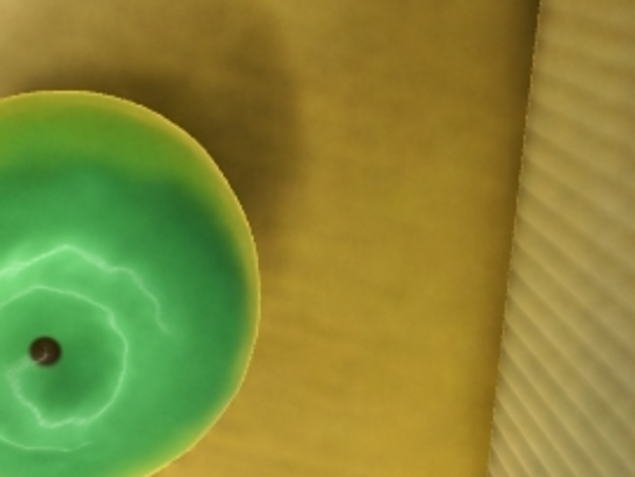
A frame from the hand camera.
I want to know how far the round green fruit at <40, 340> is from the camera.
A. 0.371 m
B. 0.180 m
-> B. 0.180 m
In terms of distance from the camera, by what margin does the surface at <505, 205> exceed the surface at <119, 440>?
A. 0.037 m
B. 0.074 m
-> B. 0.074 m
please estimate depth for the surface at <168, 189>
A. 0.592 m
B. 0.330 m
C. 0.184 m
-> C. 0.184 m
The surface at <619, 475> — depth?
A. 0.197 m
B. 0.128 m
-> A. 0.197 m
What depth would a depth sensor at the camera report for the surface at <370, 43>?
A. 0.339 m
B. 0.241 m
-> B. 0.241 m
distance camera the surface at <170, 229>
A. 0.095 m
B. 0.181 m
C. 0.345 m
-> B. 0.181 m
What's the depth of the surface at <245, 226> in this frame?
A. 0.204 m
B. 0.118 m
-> A. 0.204 m
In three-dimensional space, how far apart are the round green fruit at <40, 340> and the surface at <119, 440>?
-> 0.022 m
